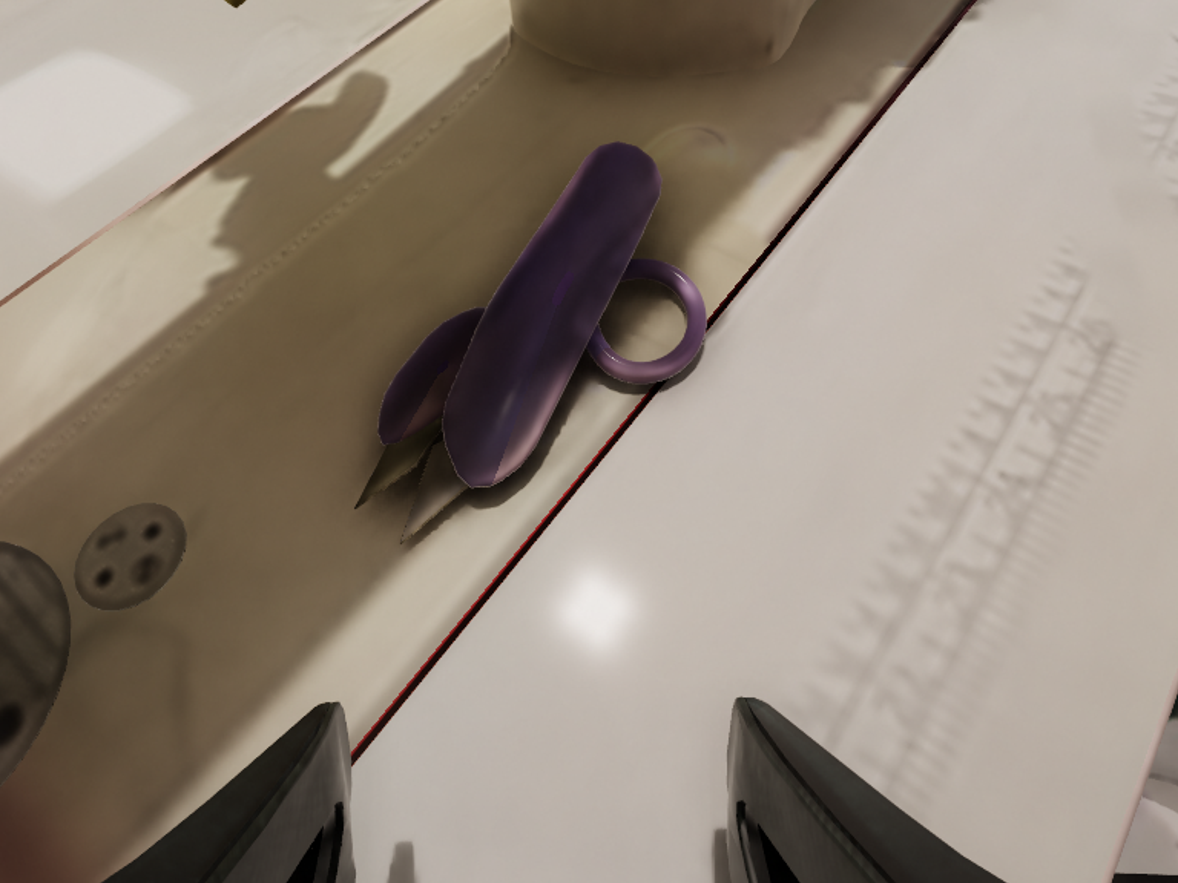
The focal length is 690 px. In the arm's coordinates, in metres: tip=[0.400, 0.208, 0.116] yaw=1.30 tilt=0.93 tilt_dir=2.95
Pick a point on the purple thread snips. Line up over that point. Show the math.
Purple thread snips: at (485, 359)
Spot straight below the gripper: (555, 775)
Error right in the picture ≈ -0.012 m
Error up in the picture ≈ 0.087 m
Picture right, in the arm's axes = (cos(yaw), sin(yaw)) = (cos(1.30), sin(1.30)) = (0.267, 0.964)
Picture up, in the arm's axes = (-sin(yaw), cos(yaw)) = (-0.964, 0.267)
Move = error right * picture right + error up * picture up = -0.012 * (0.267, 0.964) + 0.087 * (-0.964, 0.267) = (-0.087, 0.012) m
Goal = tip + move = (0.400, 0.208) + (-0.087, 0.012) = (0.313, 0.220) m
Length of the move = sqrt((-0.087)^2 + 0.012^2) = 0.088 m
Lined up before moving (within 0.02 m)? 0.088 >= 0.02, so no
